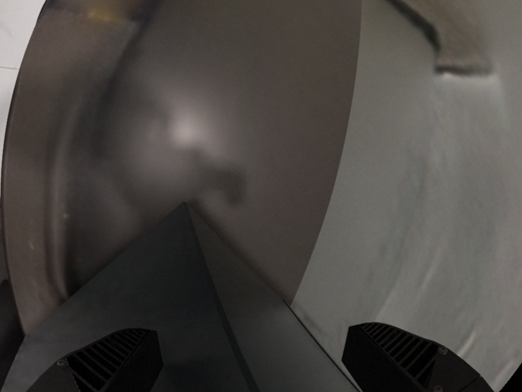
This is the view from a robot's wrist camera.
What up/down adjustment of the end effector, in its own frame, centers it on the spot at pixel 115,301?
down 3.0cm
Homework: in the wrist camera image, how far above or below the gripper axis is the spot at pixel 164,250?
up 1.5cm
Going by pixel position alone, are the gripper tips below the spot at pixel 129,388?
no
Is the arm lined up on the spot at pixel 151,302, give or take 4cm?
no
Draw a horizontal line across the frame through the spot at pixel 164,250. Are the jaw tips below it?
yes
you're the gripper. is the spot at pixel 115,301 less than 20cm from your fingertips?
yes
